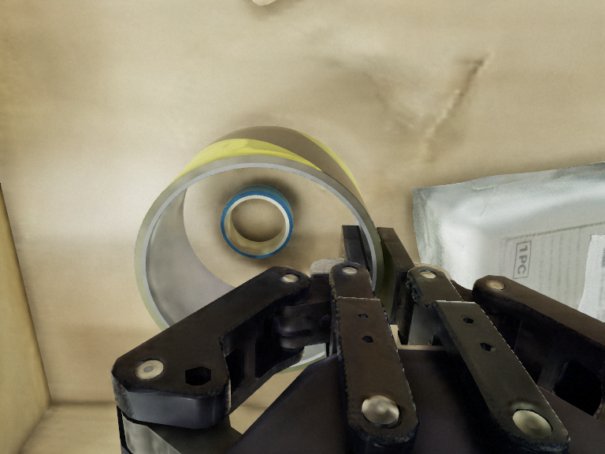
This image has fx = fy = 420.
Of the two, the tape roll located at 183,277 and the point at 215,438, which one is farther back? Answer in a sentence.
Between the tape roll located at 183,277 and the point at 215,438, the one lying at greater depth is the tape roll located at 183,277.
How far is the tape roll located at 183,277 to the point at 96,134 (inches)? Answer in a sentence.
A straight line from the tape roll located at 183,277 to the point at 96,134 would be 3.2 in long.
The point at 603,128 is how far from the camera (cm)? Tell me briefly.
The depth of the point at 603,128 is 20.2 cm.
